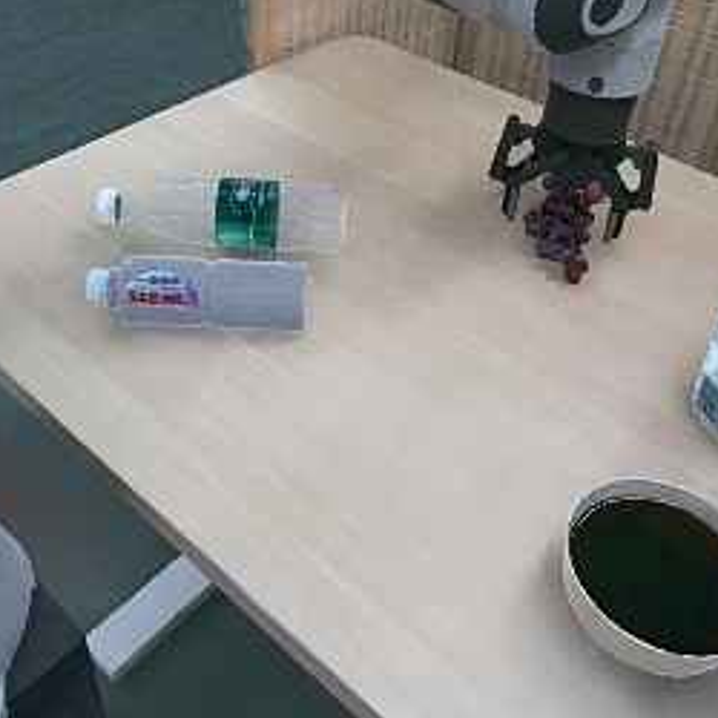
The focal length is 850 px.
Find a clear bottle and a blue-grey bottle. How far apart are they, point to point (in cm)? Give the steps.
Clear bottle: at (202, 219), depth: about 75.8 cm
Blue-grey bottle: at (147, 294), depth: about 67.6 cm
Difference in the image plane: about 6.8 cm
Depth difference = 75.8 - 67.6 = 8.2 cm
Distance = sqrt(difference in the image plane^2 + depth difference^2) = sqrt(6.8^2 + 8.2^2) = 10.7 cm
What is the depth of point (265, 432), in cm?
63.0
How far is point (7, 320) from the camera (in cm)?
71.1
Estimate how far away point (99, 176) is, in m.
0.89
